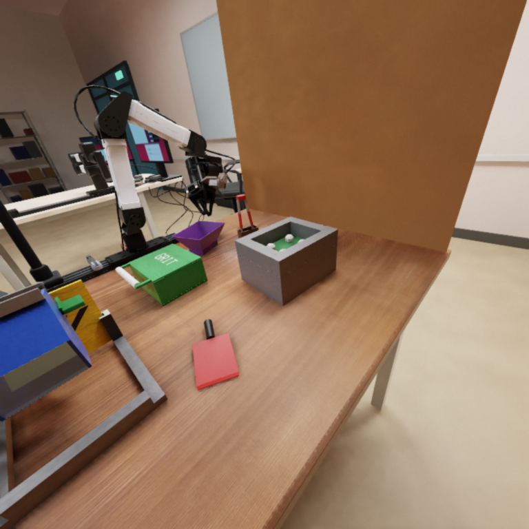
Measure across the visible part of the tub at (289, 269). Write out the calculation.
Real size: about 25.5 cm
Opposite edges: (242, 280), (337, 239)
Size in pixels = sqrt((337 - 242)^2 + (280 - 239)^2) = 103 px
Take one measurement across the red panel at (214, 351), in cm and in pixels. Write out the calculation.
Real size: about 6.9 cm
Opposite edges: (193, 357), (232, 347)
Size in pixels = sqrt((232 - 193)^2 + (357 - 347)^2) = 40 px
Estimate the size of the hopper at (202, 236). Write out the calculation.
Real size: about 14.1 cm
Opposite edges: (186, 246), (223, 224)
Size in pixels = sqrt((223 - 186)^2 + (246 - 224)^2) = 43 px
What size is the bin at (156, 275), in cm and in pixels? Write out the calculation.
Real size: about 16.2 cm
Opposite edges: (136, 288), (201, 259)
Size in pixels = sqrt((201 - 136)^2 + (288 - 259)^2) = 71 px
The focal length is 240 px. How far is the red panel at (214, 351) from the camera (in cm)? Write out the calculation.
Distance from the camera = focal length * real size / size in pixels = 240 * 6.9 / 40 = 41.4 cm
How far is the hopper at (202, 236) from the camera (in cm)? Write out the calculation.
Distance from the camera = focal length * real size / size in pixels = 240 * 14.1 / 43 = 78.7 cm
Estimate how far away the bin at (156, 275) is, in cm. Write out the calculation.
Distance from the camera = focal length * real size / size in pixels = 240 * 16.2 / 71 = 54.8 cm
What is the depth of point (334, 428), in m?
0.31
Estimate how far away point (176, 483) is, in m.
0.28
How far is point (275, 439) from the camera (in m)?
0.31
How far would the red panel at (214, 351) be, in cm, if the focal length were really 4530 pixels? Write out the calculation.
Distance from the camera = focal length * real size / size in pixels = 4530 * 6.9 / 40 = 781.4 cm
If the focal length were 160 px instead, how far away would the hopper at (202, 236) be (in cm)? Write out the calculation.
Distance from the camera = focal length * real size / size in pixels = 160 * 14.1 / 43 = 52.5 cm
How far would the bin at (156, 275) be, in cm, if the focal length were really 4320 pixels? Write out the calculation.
Distance from the camera = focal length * real size / size in pixels = 4320 * 16.2 / 71 = 985.7 cm
